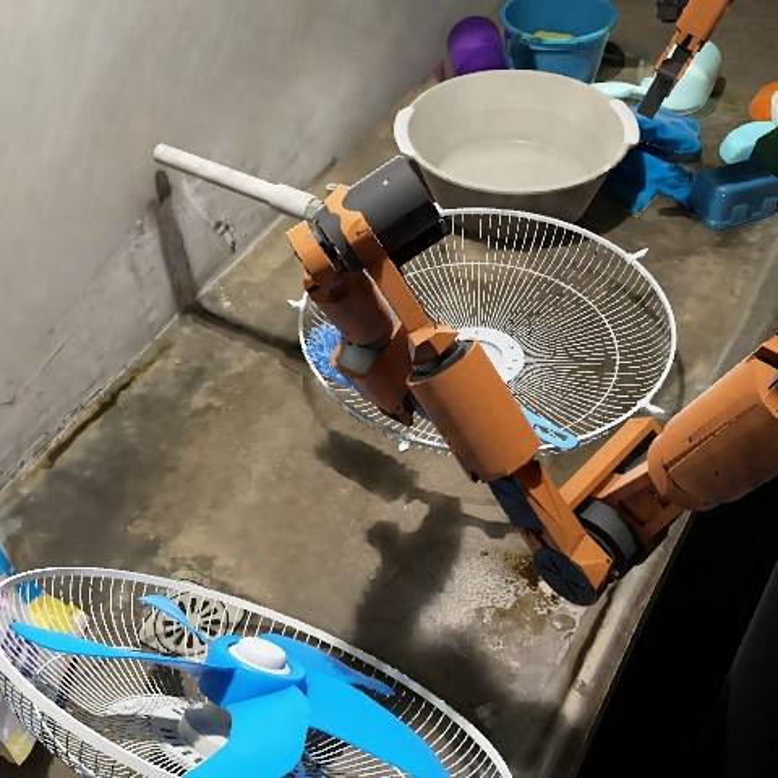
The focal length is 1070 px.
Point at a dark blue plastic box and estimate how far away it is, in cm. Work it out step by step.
Location: (715, 195)
Edges: (727, 165), (742, 224)
Span in pixels = sqrt((742 - 727)^2 + (224 - 165)^2) = 61 px
True span ≈ 8.3 cm
Depth = focal length * true span / span in pixels = 1070 * 8.3 / 61 = 145.6 cm
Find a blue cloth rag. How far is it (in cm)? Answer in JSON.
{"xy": [624, 183], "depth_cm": 148.7}
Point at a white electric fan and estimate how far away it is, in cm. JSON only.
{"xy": [245, 691], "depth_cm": 78.3}
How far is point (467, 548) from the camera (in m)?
1.09
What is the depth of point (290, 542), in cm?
111.7
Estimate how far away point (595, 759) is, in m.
1.47
